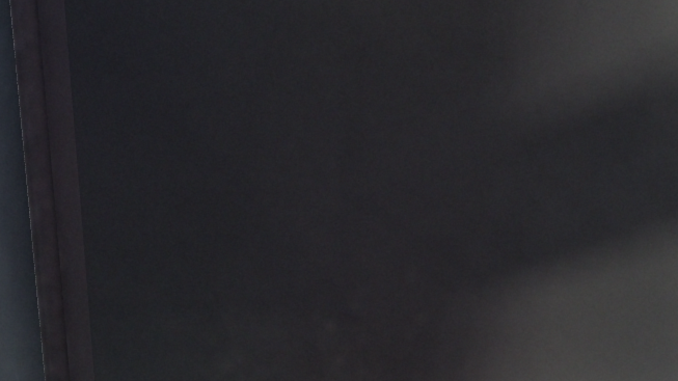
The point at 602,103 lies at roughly 10.8 centimetres from the camera.
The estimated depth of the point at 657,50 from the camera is 10.6 centimetres.
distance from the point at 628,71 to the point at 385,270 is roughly 2.7 centimetres
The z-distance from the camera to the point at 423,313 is 11.4 centimetres.
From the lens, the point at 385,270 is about 11.3 centimetres away.
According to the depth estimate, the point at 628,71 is 10.7 centimetres from the camera.
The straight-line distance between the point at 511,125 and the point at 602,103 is 0.8 centimetres.
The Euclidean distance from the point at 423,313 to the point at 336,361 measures 0.9 centimetres.
